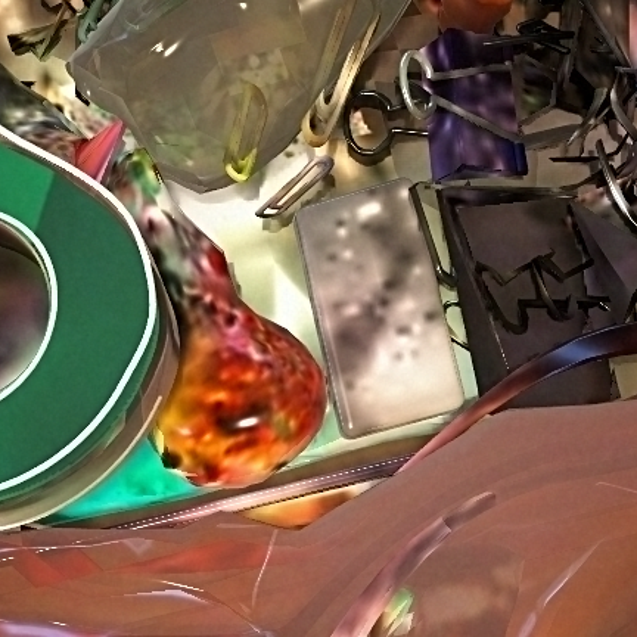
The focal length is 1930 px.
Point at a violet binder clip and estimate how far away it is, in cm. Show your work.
Pixel: (469, 112)
Endpoints: (343, 113), (514, 99)
Apparent size = sqrt((514 - 343)^2 + (113 - 99)^2) = 172 px
Real size ≈ 3.2 cm
Distance = focal length * real size / apparent size = 1930 * 3.2 / 172 = 35.9 cm
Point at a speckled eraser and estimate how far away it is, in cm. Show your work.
Pixel: (372, 264)
Endpoints: (349, 193), (404, 426)
Apparent size = sqrt((404 - 349)^2 + (426 - 193)^2) = 239 px
Real size ≈ 4.5 cm
Distance = focal length * real size / apparent size = 1930 * 4.5 / 239 = 36.3 cm
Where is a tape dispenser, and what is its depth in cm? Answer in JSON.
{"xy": [2, 410], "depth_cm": 28.5}
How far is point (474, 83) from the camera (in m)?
0.36
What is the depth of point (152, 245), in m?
0.34
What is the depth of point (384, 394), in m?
0.36
